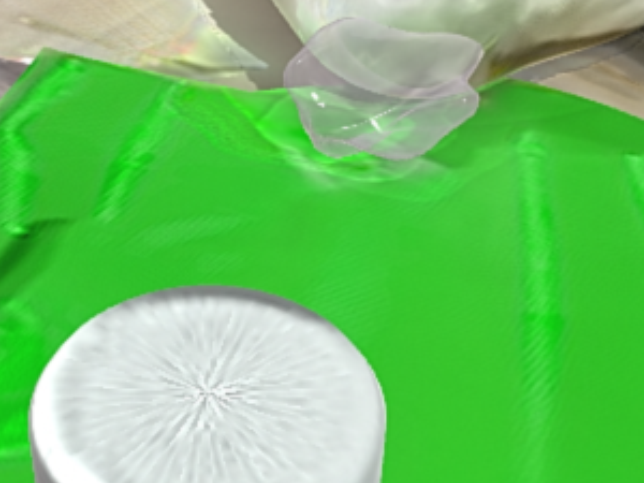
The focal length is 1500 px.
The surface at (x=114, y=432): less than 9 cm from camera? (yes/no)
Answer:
No
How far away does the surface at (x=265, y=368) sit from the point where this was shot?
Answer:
About 12.9 cm
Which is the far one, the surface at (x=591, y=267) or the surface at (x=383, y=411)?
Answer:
The surface at (x=591, y=267)
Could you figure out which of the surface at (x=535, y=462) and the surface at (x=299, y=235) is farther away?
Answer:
The surface at (x=299, y=235)
